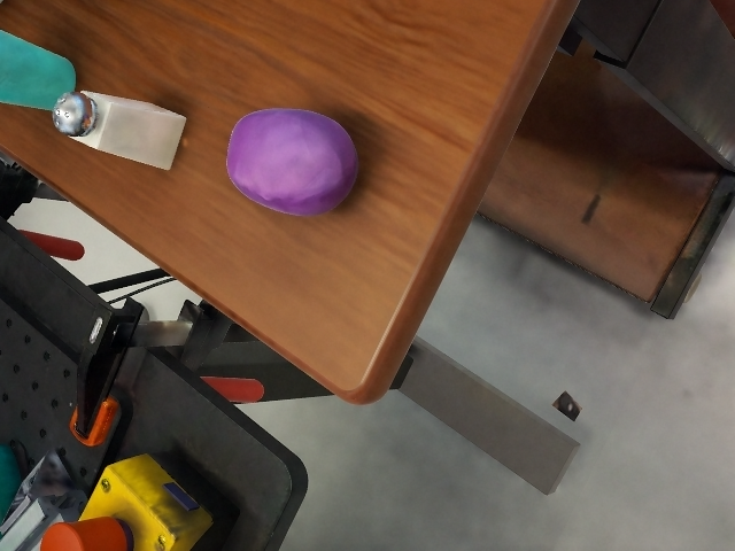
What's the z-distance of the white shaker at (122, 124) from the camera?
52.4 cm
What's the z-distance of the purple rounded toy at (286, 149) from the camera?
44.7 cm
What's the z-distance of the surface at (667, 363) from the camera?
112.1 cm
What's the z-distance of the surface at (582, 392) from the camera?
117.6 cm
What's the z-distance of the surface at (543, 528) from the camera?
119.2 cm
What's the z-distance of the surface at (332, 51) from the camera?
50.5 cm
